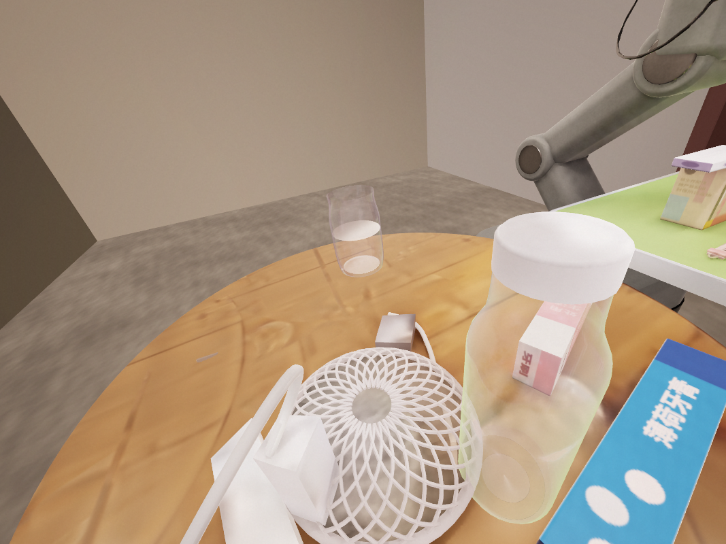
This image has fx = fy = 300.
please estimate depth for the blue box located at 652,478
I need it in cm.
17.3 centimeters
How far back from the lens is the drinking glass located at 354,258? I need it in cm.
47.7 centimeters
Tell me the distance from the viewpoint to the clear bottle located at 554,368. I need it in cm.
12.9 centimeters
What's the camera's distance to point 673,296? I need it in cm.
93.8 centimeters
please estimate depth for point 307,397
I need it in cm.
27.0 centimeters
